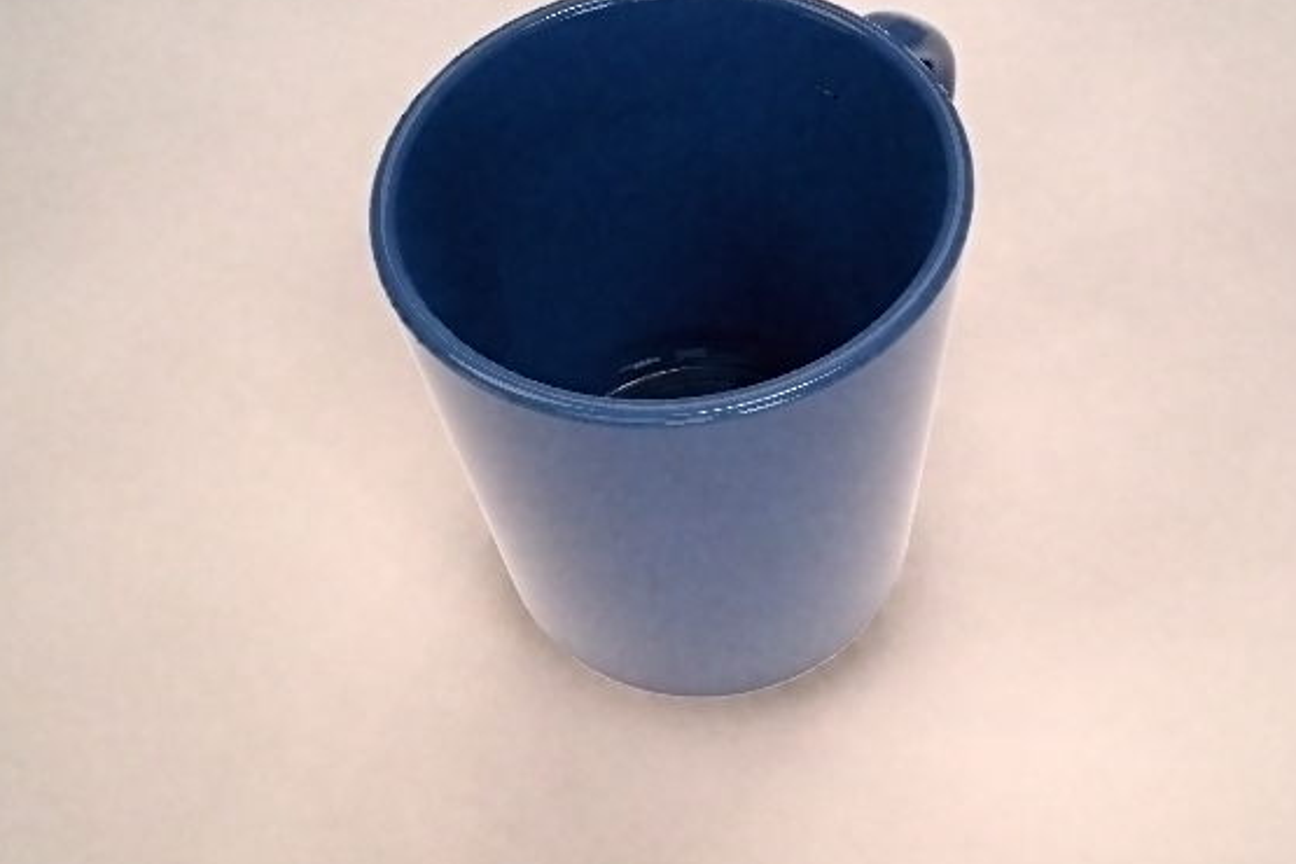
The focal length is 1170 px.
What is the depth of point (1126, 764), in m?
0.207
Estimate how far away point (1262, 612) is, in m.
0.220
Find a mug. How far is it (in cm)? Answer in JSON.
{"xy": [732, 194], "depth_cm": 20.7}
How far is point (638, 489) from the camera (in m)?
0.149
